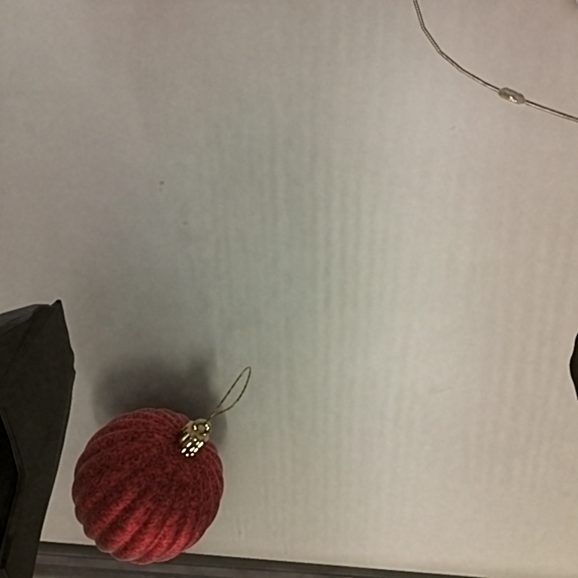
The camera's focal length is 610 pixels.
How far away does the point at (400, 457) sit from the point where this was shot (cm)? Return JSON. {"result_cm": 25.7}
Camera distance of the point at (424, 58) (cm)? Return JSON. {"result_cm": 18.0}
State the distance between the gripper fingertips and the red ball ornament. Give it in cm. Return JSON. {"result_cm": 14.3}
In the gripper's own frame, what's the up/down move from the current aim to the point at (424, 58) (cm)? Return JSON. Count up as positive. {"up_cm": 2.4}
